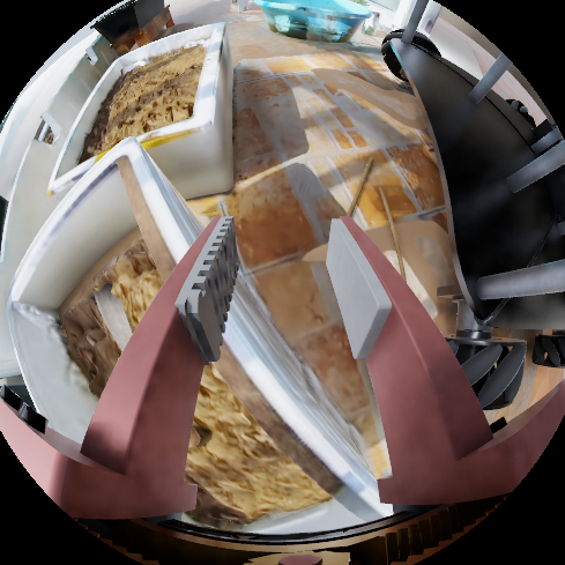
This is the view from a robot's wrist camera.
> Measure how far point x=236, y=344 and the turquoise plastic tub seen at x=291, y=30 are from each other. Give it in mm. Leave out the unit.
780
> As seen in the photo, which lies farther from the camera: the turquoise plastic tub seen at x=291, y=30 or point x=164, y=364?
turquoise plastic tub seen at x=291, y=30
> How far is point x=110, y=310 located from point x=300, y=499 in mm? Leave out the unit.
279
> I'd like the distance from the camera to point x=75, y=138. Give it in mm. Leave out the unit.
171
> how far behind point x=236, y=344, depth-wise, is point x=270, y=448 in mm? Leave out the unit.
66
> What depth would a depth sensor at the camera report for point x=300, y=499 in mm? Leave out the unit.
149
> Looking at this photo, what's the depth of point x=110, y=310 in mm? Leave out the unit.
171
